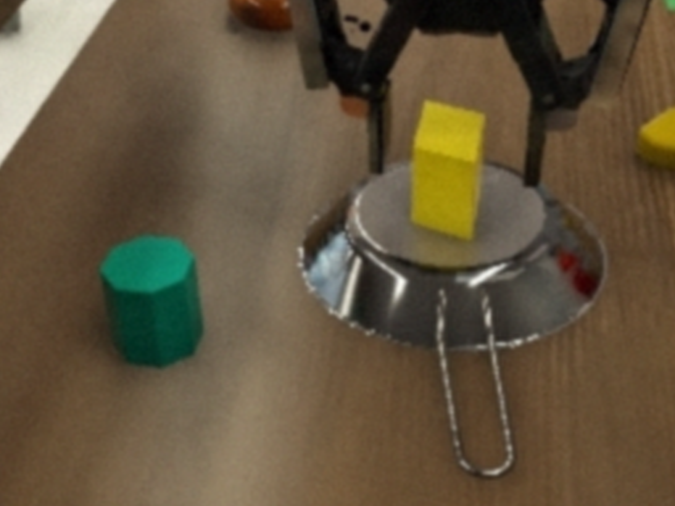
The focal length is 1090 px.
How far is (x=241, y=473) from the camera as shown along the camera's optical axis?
40.4cm

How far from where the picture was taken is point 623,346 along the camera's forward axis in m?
0.457

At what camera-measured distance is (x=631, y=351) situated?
45.5 cm

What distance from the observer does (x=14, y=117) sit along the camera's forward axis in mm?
2079

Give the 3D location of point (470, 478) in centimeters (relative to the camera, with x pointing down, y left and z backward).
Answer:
(8.0, -4.6, -40.2)

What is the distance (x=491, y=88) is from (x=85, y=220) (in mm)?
247

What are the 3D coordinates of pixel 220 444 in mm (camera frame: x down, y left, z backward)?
(73, 45, -416)

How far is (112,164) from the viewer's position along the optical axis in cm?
58.1

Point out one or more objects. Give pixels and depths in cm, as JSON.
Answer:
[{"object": "teal octagonal prism", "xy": [143, 272], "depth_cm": 43.5}, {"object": "yellow block", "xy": [452, 180], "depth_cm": 46.3}, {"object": "silver pan", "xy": [491, 301], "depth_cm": 45.9}]

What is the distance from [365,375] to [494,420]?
54 mm

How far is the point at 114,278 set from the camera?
1.419 feet

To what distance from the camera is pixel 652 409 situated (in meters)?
0.429

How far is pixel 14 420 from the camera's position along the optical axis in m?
0.427

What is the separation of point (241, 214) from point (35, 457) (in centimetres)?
17.5
